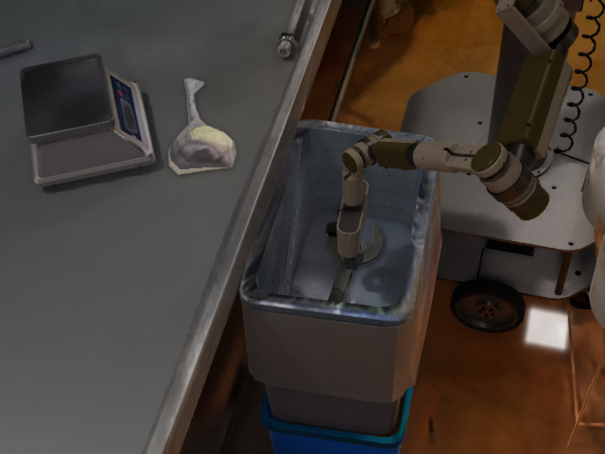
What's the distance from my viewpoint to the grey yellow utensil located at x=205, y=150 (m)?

2.11 m

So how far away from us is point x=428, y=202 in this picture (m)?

2.15 m

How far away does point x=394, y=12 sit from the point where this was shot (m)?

3.59 m

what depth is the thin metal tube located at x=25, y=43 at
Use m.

2.35 m

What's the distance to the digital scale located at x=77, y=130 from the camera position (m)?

2.00 m

